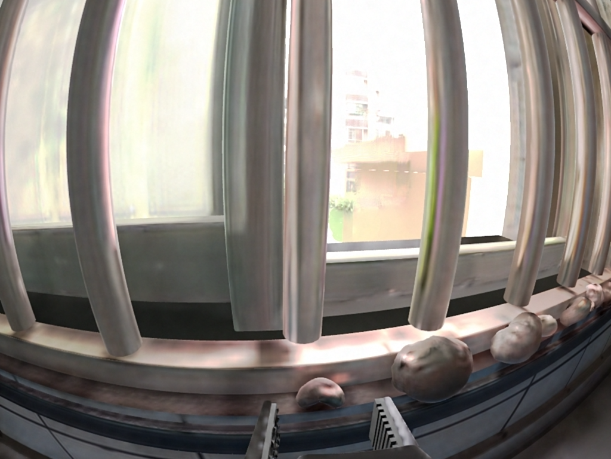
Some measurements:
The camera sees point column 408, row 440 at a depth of seven centimetres.
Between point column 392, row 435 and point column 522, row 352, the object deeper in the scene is point column 522, row 352.
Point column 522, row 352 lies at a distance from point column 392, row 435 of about thirteen centimetres.
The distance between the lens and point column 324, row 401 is thirteen centimetres.
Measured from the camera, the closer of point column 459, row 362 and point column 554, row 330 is point column 459, row 362.
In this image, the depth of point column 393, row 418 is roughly nine centimetres.
